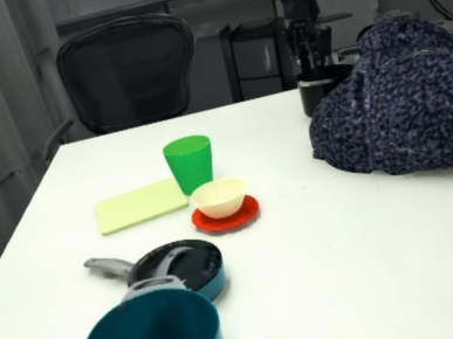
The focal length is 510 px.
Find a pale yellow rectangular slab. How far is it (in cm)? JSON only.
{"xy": [122, 206], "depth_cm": 81.8}
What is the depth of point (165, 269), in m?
0.562
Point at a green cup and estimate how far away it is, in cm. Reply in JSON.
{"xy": [189, 154], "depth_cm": 76.7}
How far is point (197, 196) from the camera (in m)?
0.742
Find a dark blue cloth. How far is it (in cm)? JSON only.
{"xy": [433, 101], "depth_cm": 67.8}
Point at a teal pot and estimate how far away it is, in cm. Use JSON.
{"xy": [158, 331], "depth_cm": 48.4}
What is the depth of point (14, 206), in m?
1.518
